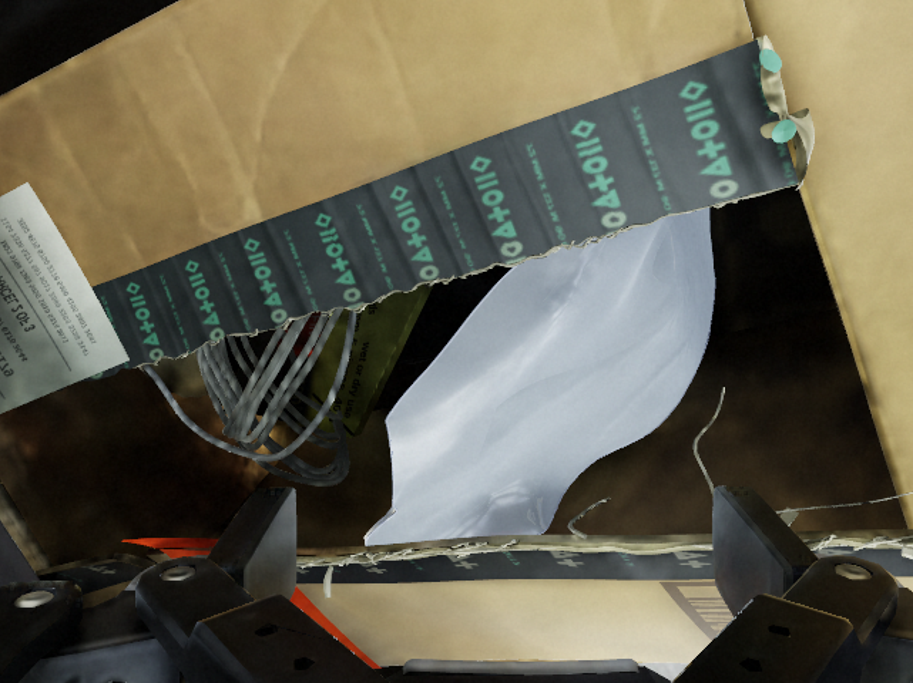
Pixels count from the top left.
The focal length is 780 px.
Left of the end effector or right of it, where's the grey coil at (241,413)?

left

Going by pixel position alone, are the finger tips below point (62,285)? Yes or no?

Yes.

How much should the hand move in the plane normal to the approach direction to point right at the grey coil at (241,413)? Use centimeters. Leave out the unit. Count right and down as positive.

-11.2, +2.8

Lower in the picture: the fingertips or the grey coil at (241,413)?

The fingertips.

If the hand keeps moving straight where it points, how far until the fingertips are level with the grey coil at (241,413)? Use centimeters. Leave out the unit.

18.2

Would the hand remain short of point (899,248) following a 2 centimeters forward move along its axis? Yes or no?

Yes.

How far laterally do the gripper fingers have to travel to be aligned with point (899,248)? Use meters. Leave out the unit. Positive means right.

+0.107

